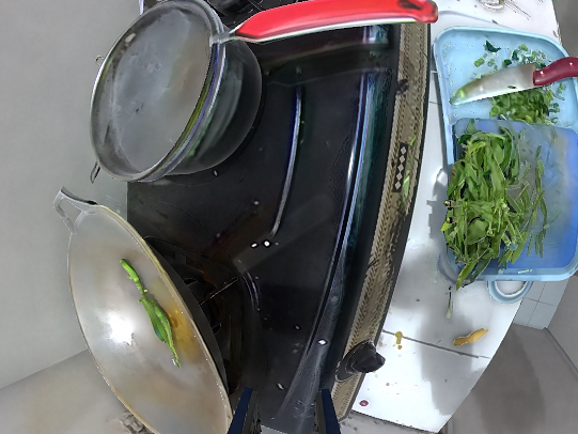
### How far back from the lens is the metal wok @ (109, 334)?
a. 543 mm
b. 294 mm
b

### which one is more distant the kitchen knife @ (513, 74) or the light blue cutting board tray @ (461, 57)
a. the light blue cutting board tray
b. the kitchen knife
a

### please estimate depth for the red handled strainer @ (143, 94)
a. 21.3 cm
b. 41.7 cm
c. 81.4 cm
a

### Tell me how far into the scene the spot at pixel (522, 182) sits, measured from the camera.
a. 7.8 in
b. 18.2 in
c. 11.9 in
a

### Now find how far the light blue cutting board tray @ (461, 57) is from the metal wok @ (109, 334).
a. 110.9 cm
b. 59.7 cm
b

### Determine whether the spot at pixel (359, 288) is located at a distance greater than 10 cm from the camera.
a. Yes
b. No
a

